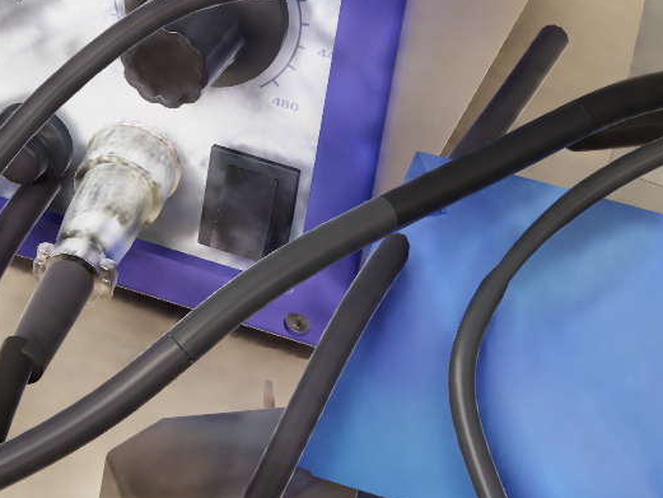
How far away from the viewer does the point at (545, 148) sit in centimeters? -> 54.8 centimetres
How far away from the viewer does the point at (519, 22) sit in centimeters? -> 70.5 centimetres
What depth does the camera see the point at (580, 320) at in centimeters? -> 55.3 centimetres
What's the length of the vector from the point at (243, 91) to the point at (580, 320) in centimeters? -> 7.0 centimetres
